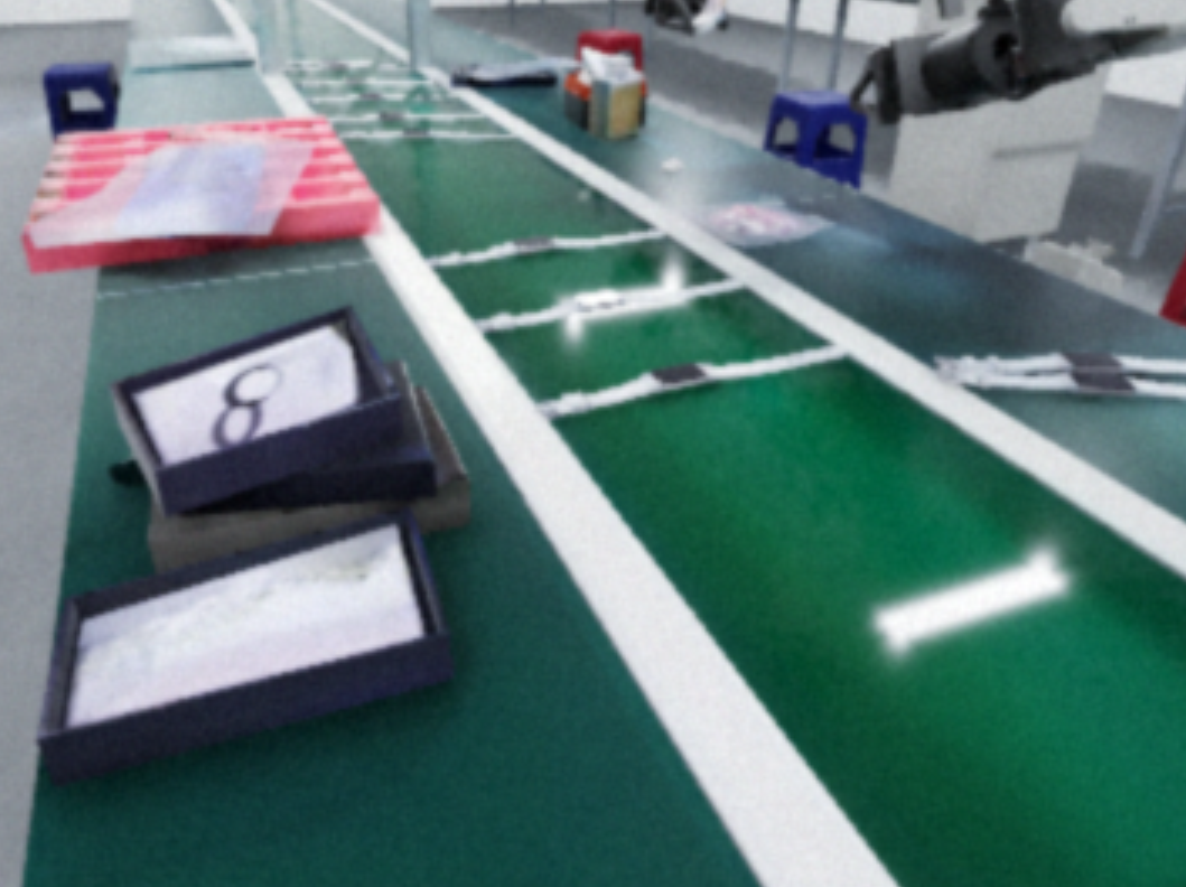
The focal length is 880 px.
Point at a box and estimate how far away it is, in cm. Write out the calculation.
Location: (300, 388)
Edge pixels: (131, 452), (386, 367)
Apparent span = √((386 - 131)² + (452 - 367)²) = 269 px
Physical span ≈ 14.8 cm
Depth = focal length × physical span / apparent span = 880 × 14.8 / 269 = 48.4 cm
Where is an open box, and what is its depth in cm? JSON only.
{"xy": [199, 626], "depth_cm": 43.1}
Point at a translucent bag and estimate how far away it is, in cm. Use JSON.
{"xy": [159, 179], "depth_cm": 98.0}
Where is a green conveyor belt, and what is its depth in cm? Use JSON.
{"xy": [1060, 767], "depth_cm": 38.9}
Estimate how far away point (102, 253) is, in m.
0.890
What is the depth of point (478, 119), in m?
1.503
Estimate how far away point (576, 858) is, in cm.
35.1
